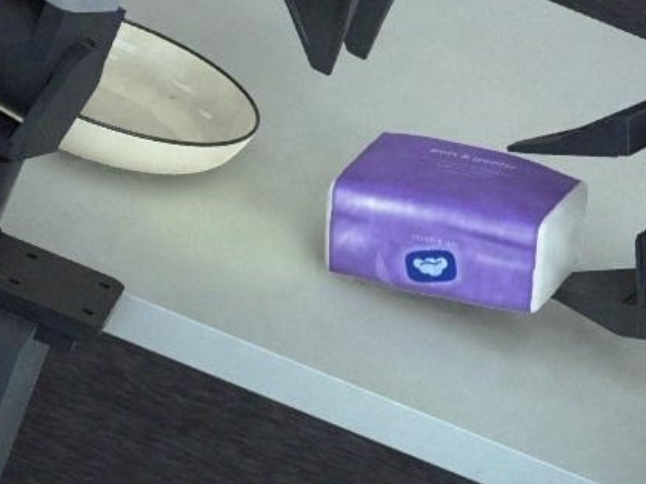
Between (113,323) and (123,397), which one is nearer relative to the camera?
(113,323)

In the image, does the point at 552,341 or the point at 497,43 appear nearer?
the point at 552,341

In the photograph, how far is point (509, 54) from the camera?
2636 mm

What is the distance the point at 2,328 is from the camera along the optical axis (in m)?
1.95

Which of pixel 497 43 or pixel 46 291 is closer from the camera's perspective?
pixel 46 291

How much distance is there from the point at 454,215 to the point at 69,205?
209mm

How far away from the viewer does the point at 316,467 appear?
3832 millimetres

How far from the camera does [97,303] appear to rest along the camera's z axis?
198.7 centimetres

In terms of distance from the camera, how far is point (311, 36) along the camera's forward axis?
217.9 cm

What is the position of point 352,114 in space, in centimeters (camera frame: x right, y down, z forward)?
(1.8, -7.9, 241.4)

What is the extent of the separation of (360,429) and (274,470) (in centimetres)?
175.5

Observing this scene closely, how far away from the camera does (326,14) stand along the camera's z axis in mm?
2172

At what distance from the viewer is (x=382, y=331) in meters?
2.12

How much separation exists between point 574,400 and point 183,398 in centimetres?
176.7

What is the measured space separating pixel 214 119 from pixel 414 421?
1.026 ft

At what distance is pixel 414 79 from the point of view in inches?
99.12

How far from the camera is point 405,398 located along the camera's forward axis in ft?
6.70

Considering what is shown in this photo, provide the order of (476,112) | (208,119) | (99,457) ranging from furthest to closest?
1. (99,457)
2. (476,112)
3. (208,119)

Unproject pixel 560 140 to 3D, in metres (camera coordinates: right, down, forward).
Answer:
(0.130, -0.056, 2.148)

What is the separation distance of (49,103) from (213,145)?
0.819 feet

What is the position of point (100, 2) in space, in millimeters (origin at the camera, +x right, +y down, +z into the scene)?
(-111, -119, 1952)

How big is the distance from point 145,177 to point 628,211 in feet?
1.23

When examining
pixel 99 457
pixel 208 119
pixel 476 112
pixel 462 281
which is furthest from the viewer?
pixel 99 457
